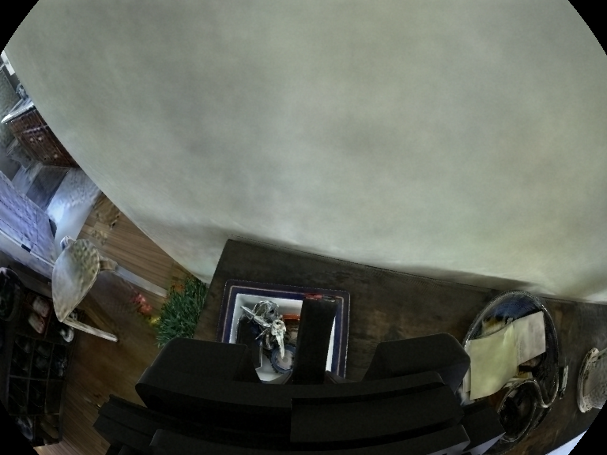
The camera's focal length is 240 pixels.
The white paper at (532,333) and the bushy green plant at (178,330) sit about 0.91 m from each other.
The point at (442,450) lies at roughly 0.02 m from the camera.
From the viewpoint of this photo, the white paper at (532,333) is 0.25 m away.
The pale yellow paper at (499,363) sits 0.24 m from the camera.
Relative to the camera, the bushy green plant at (178,330) sits at a depth of 0.65 m.
The Euclidean distance from the stool at (69,289) to the pale yellow paper at (499,363) measures 1.19 m.
In the real scene, the point at (543,330) and the point at (214,204) are separated by 0.57 m, point to point.
The stool at (69,289) sits 0.56 m from the camera.
